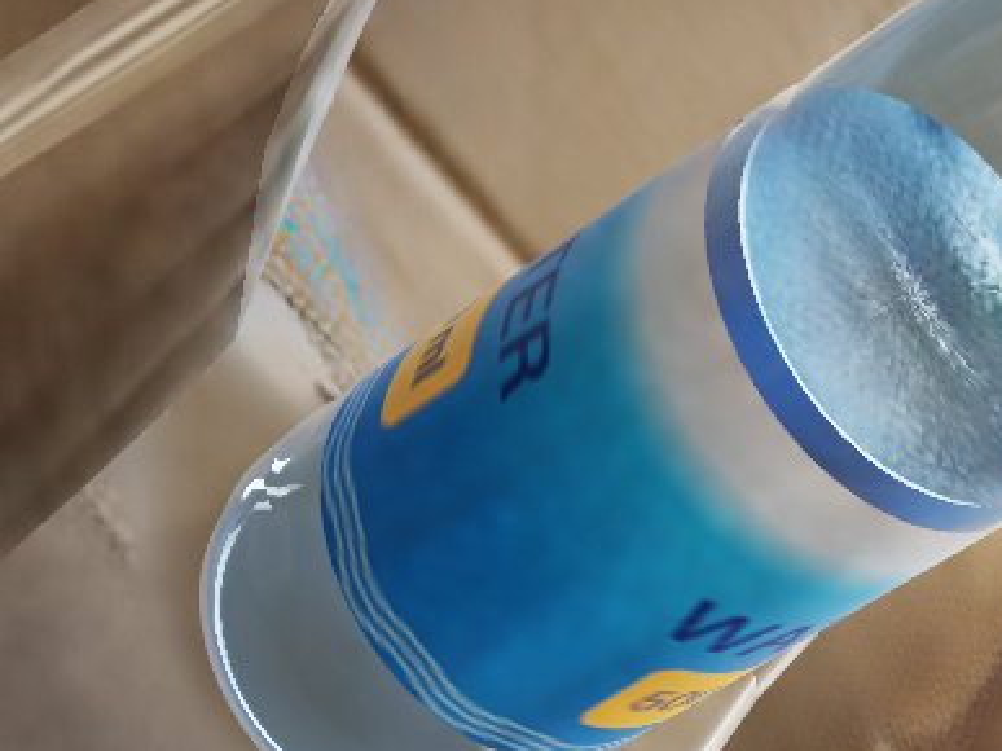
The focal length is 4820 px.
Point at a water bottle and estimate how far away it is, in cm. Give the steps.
Pixel: (677, 457)
Edge pixels: (716, 137), (965, 548)
Apparent span = sqrt((965 - 716)^2 + (548 - 137)^2) = 481 px
Actual span ≈ 6.2 cm
Depth = focal length * actual span / apparent span = 4820 * 6.2 / 481 = 62.1 cm
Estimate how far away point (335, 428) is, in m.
0.665
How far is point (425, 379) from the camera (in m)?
0.650
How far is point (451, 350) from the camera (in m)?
0.649
